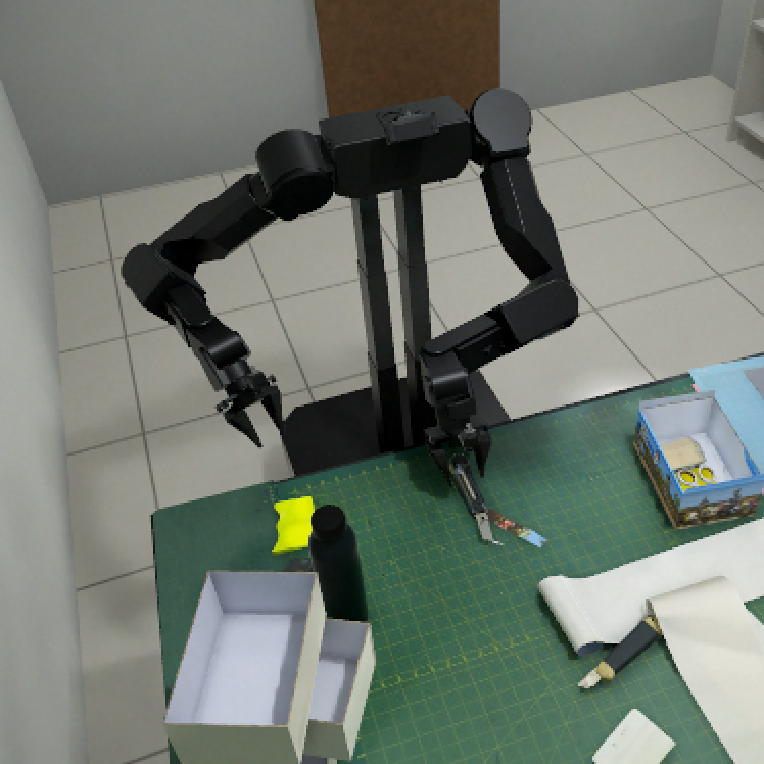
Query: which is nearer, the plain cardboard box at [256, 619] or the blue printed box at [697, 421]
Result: the plain cardboard box
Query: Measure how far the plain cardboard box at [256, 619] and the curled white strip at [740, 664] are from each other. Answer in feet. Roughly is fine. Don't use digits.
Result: two feet
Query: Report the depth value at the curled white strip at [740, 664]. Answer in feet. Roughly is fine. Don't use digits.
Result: four feet
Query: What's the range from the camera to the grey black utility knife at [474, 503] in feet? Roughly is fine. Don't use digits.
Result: five feet
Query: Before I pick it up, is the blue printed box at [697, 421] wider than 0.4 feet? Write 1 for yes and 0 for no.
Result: 1
